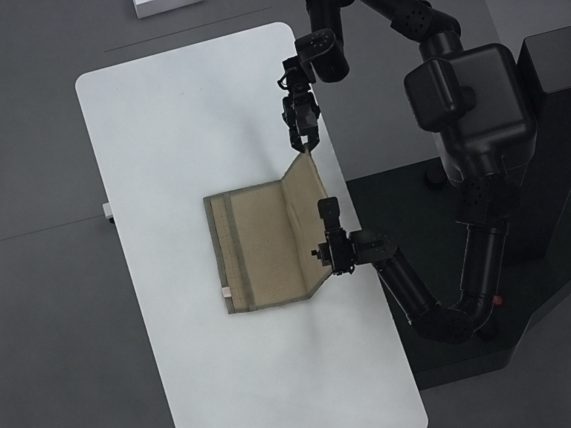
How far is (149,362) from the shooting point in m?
5.341

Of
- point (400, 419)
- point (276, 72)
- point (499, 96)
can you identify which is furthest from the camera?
point (276, 72)

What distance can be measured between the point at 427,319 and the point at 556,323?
141.4cm

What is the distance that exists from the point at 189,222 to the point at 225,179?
0.152 meters

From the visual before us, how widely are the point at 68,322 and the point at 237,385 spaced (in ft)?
3.439

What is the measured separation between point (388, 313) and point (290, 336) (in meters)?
0.255

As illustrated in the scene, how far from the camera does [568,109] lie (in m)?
4.172

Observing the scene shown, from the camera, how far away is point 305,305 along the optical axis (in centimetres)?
456.9

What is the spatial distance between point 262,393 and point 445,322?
625 millimetres

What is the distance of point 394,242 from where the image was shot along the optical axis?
406.1cm

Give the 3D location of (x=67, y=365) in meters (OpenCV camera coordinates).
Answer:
(-0.643, 0.448, 5.337)

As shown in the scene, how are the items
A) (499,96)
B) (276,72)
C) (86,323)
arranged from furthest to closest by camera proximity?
(86,323) → (276,72) → (499,96)

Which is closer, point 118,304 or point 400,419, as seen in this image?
point 400,419

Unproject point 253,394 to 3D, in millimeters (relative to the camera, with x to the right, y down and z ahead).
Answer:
(-80, 448, 4479)

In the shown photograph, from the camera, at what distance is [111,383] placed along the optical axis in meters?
5.317

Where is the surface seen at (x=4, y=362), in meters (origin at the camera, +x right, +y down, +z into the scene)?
(-0.830, 0.437, 5.341)

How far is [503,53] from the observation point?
417.1cm

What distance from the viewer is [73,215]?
551.5 cm

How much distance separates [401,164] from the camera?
5.577 meters

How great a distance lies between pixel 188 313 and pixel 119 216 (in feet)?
1.050

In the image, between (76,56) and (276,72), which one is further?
(76,56)

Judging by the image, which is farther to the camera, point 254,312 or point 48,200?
point 48,200

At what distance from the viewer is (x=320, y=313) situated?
4.562 meters
